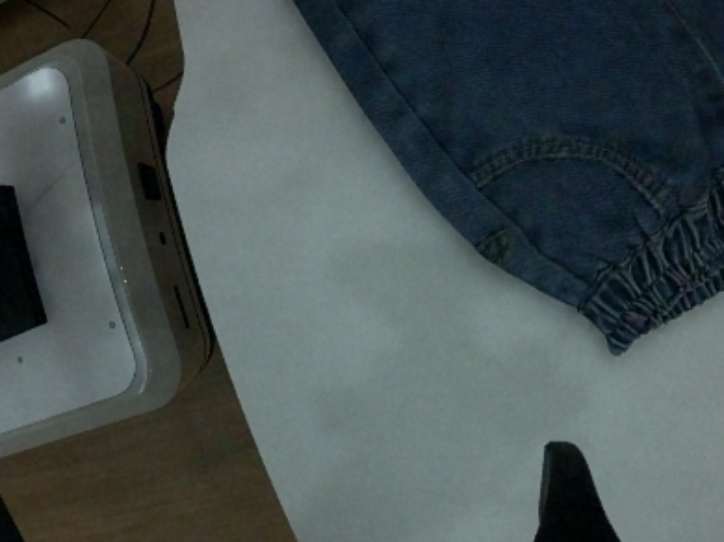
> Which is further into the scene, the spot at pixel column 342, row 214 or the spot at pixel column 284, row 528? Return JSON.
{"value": "spot at pixel column 284, row 528"}
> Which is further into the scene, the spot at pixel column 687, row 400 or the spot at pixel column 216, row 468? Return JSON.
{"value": "spot at pixel column 216, row 468"}
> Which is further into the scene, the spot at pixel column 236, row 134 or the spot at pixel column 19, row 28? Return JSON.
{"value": "spot at pixel column 19, row 28"}
